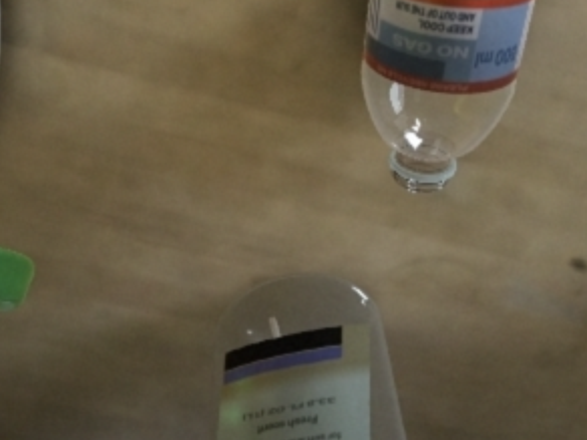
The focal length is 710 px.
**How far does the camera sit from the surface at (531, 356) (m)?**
~0.431 m

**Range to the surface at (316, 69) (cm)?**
~31.6 cm

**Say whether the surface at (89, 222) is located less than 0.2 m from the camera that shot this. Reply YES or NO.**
NO

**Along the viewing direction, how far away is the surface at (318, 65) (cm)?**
~31.5 cm

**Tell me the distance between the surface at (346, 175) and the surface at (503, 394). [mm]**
~192 mm

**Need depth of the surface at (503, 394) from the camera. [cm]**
~45.1 cm

